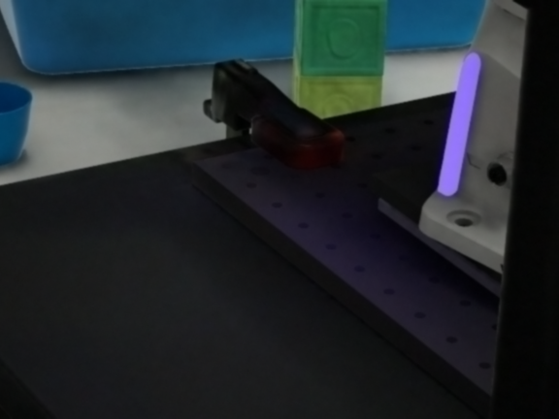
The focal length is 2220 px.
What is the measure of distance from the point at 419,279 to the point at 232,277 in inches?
3.59

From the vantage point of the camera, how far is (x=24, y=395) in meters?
0.970

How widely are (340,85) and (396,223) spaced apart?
1.204ft

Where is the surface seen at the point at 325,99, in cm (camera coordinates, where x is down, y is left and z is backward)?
(-7.2, -3.0, -145.6)

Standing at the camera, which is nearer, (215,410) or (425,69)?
(215,410)

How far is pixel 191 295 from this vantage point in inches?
41.28

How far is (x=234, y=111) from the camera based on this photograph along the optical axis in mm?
1203

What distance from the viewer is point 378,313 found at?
3.342ft

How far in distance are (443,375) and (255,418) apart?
0.293ft

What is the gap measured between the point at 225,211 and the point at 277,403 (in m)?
0.188

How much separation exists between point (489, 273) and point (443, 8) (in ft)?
2.041

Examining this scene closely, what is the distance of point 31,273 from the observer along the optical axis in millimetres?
1061

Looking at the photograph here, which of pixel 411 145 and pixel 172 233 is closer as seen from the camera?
pixel 172 233

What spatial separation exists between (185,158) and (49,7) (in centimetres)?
38.3

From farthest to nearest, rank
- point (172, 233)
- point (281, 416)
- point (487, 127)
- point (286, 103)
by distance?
point (286, 103) > point (172, 233) > point (487, 127) > point (281, 416)

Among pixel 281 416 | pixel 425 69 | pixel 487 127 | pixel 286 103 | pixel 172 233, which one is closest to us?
pixel 281 416

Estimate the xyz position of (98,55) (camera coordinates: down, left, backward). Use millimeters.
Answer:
(-108, 128, -1567)

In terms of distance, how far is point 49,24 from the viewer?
60.73 inches

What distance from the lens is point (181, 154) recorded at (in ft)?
3.901

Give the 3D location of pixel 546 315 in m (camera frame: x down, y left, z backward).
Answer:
(0.031, -0.077, -0.639)

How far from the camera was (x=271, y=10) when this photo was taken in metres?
1.578

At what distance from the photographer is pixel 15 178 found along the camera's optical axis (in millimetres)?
1417

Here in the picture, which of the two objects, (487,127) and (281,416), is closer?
(281,416)
